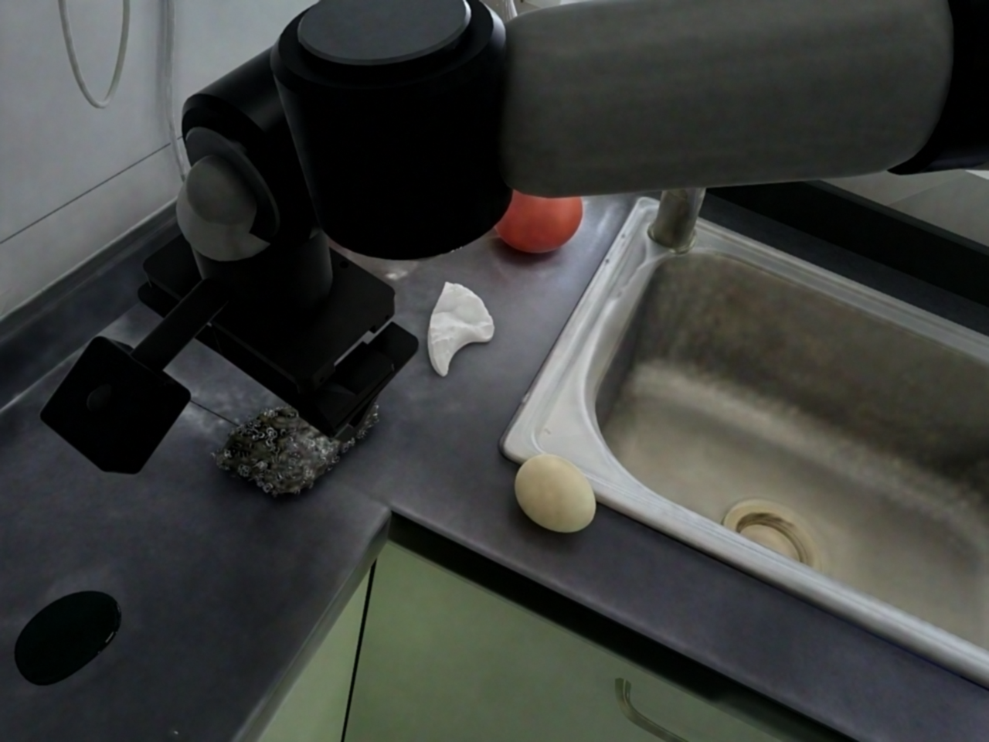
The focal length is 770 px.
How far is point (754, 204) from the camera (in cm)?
81.9
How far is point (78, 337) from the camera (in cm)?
51.6
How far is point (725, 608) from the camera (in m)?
0.485
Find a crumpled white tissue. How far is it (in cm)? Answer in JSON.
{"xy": [460, 325], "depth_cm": 58.0}
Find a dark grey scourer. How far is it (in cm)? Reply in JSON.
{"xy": [266, 439], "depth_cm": 47.2}
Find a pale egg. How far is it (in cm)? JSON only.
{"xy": [568, 501], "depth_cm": 47.0}
